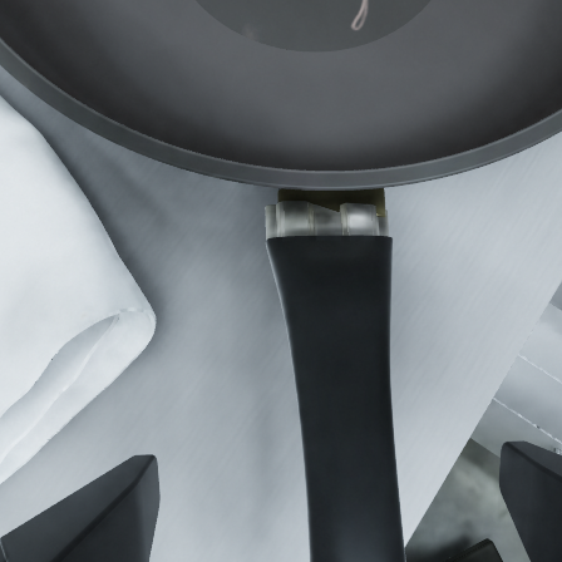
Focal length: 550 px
Range to the spot at pixel (400, 231) in centimetres? Answer in a sentence. The spot at pixel (400, 231) sits about 24 centimetres away.
How far does the camera sit from the spot at pixel (177, 521) in centimetres? Tell me briefly. About 21 centimetres.
Which of the spot at pixel (447, 261) and the spot at pixel (346, 188) is the camera farther from? Answer in a sentence. The spot at pixel (447, 261) is more distant.
I'm trying to figure out if the spot at pixel (102, 519) or the spot at pixel (11, 311) is closer to the camera. Which? Tell me briefly. The spot at pixel (102, 519).
The spot at pixel (206, 349) is how far from the camera in centimetres? Answer in a sentence. It's roughly 23 centimetres from the lens.
